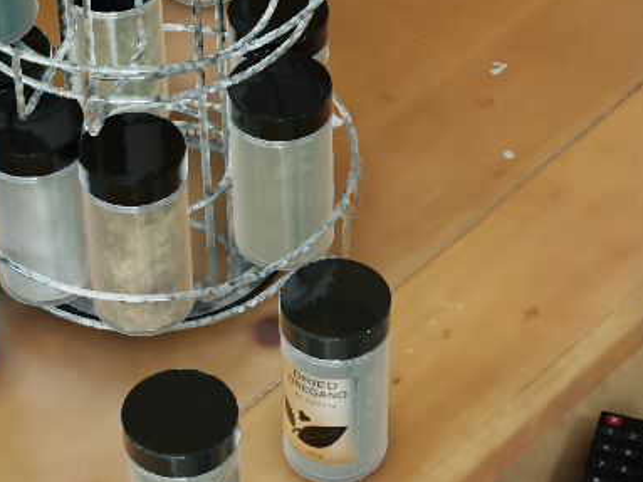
farther object (the spot at pixel <637, 34> | the wire spice rack seen at <215, 289>) ... The spot at pixel <637, 34>.
d(the spot at pixel <637, 34>, the wire spice rack seen at <215, 289>) ... 29.6 cm.
dist the spot at pixel <415, 121> to the spot at pixel <54, 447> ... 25.1 cm.
the spot at pixel <162, 361> to the spot at pixel <336, 130> dist ... 16.3 cm.
camera depth of the spot at pixel <162, 361> ... 109.1 cm.
the spot at pixel <336, 130> depth from viewpoint ... 119.3 cm.
range the spot at pixel <168, 371> to the spot at pixel <289, 133> ... 13.2 cm.
